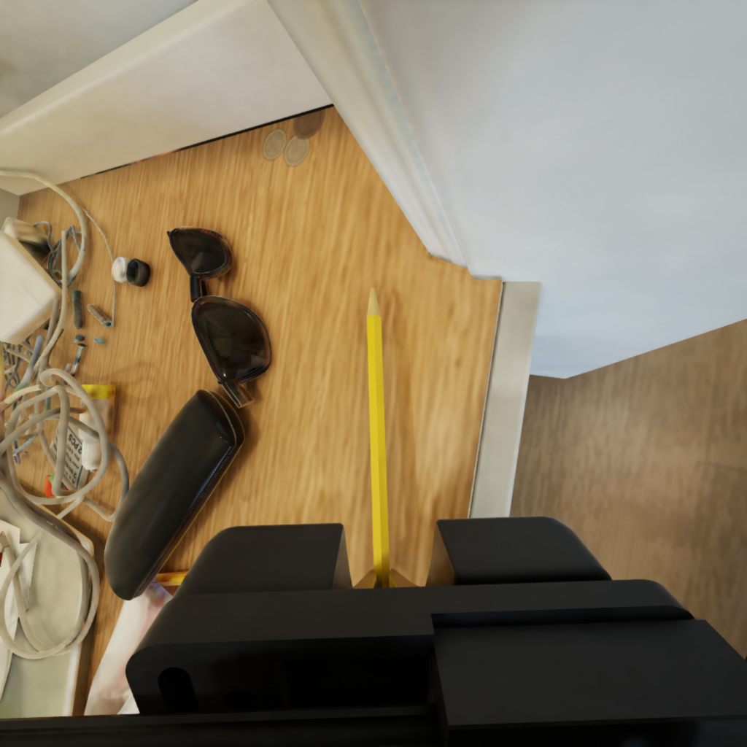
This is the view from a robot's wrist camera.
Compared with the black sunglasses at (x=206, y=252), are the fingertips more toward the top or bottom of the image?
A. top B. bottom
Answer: B.
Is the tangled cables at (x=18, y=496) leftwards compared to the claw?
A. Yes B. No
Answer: A.
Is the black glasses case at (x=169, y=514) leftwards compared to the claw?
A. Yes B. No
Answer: A.
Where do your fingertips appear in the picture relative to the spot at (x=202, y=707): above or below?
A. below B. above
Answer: B.
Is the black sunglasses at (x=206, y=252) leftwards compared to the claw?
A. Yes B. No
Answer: A.
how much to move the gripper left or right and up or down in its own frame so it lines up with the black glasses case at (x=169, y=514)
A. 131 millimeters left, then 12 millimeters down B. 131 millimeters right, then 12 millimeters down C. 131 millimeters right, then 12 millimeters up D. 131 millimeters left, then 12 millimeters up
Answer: A.
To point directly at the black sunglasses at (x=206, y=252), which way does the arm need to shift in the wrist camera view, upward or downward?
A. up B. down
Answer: A.
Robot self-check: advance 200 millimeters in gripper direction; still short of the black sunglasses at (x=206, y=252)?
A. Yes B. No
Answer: B.
